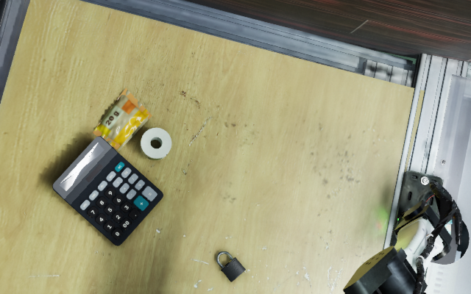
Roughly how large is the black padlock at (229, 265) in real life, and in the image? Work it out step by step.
Physical span ≈ 5.2 cm
Opposite edges: (218, 252), (238, 276)
Span in the image = √((238 - 218)² + (276 - 252)²) = 31 px
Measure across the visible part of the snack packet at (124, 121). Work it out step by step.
Physical span ≈ 6.0 cm
Opposite edges: (109, 110), (137, 131)
Span in the image = √((137 - 109)² + (131 - 110)²) = 35 px
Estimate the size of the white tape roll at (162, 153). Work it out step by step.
Physical span ≈ 5.4 cm
Opposite edges: (155, 127), (155, 160)
Span in the image = 160 - 127 = 33 px
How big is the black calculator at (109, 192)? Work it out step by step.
Physical span ≈ 15.2 cm
Opposite edges: (74, 160), (141, 221)
Span in the image = √((141 - 74)² + (221 - 160)²) = 91 px
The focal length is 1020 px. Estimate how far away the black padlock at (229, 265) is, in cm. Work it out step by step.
Distance = focal length · physical span / span in the image = 1020 · 5.2 / 31 = 171.1 cm
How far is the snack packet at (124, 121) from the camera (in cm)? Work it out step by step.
Distance = focal length · physical span / span in the image = 1020 · 6.0 / 35 = 174.9 cm
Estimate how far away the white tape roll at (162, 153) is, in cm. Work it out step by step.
Distance = focal length · physical span / span in the image = 1020 · 5.4 / 33 = 166.9 cm
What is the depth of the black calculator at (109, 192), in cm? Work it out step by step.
Distance = focal length · physical span / span in the image = 1020 · 15.2 / 91 = 170.4 cm
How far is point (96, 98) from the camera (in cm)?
174.7
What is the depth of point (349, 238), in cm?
178.2
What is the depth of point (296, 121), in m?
1.79
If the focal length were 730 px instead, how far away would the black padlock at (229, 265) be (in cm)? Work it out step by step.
Distance = focal length · physical span / span in the image = 730 · 5.2 / 31 = 122.5 cm
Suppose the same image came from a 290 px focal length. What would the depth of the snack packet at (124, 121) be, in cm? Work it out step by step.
Distance = focal length · physical span / span in the image = 290 · 6.0 / 35 = 49.7 cm
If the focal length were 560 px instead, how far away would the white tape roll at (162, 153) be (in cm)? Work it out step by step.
Distance = focal length · physical span / span in the image = 560 · 5.4 / 33 = 91.6 cm
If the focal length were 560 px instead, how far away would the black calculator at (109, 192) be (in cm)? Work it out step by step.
Distance = focal length · physical span / span in the image = 560 · 15.2 / 91 = 93.5 cm
